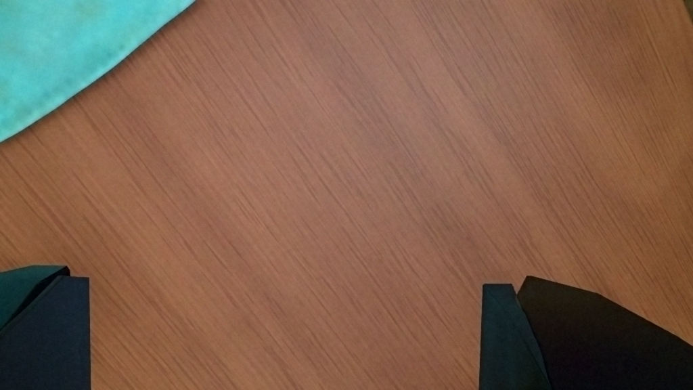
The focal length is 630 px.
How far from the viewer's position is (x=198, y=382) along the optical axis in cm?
14.2

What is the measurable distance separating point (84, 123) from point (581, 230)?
0.13 m

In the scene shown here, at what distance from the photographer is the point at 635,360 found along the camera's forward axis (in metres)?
0.04

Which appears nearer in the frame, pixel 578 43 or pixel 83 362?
pixel 83 362

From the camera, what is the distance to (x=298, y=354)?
0.490 feet

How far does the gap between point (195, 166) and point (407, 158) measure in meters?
0.05

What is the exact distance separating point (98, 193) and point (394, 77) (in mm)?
71

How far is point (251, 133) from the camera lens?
5.49 inches

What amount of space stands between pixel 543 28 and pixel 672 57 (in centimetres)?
4.5

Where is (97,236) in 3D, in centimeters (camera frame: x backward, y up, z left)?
(-13.1, -0.9, 5.2)

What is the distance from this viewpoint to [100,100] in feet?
0.42

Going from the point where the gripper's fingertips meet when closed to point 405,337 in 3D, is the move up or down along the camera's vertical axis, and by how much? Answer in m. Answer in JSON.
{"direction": "down", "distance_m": 0.020}

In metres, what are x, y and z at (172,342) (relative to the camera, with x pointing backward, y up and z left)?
(-0.139, -0.032, 0.038)

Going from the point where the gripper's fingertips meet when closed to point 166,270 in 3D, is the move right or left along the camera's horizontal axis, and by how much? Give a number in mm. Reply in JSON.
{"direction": "left", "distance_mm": 32}

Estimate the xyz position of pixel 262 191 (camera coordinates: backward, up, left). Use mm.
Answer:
(-142, 1, 19)

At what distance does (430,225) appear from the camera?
0.16 m

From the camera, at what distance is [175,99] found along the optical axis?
13.3 cm

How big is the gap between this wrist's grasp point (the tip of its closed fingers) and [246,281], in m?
0.07

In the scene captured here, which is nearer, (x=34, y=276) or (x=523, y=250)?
(x=34, y=276)

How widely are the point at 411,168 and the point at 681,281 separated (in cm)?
9.7

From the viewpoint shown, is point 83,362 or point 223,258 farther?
point 223,258

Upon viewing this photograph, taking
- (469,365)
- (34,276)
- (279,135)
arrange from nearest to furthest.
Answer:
(34,276)
(279,135)
(469,365)

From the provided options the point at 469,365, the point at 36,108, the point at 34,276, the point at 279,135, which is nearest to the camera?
the point at 34,276

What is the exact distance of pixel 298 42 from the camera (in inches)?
5.54

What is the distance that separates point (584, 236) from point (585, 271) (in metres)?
0.01

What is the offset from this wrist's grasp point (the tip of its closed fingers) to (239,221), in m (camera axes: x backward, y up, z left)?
(-0.071, 0.010, 0.017)

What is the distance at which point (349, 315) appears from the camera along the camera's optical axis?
6.02 inches
